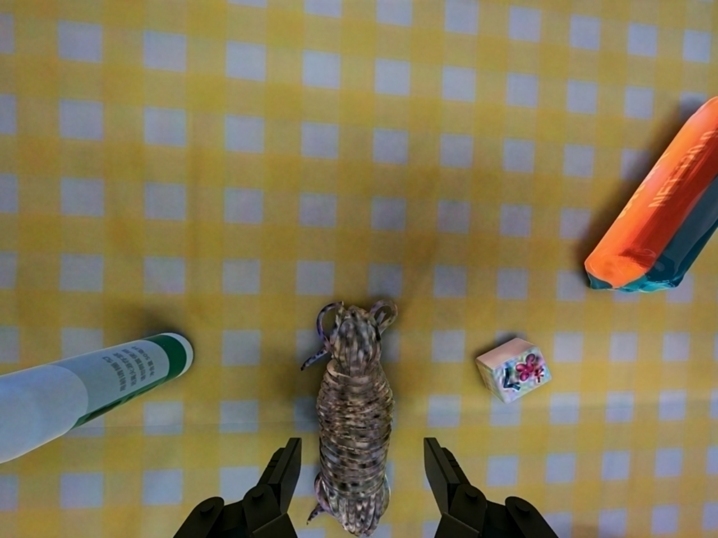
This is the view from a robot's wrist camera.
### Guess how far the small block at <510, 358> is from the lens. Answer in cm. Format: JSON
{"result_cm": 16.1}

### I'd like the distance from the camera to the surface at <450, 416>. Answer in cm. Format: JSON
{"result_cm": 17.9}

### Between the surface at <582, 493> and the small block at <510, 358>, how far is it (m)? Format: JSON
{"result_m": 0.162}

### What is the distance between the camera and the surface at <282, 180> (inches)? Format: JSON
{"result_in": 6.4}

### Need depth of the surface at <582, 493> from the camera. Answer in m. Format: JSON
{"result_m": 0.191}

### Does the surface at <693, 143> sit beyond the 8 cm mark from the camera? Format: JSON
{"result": true}

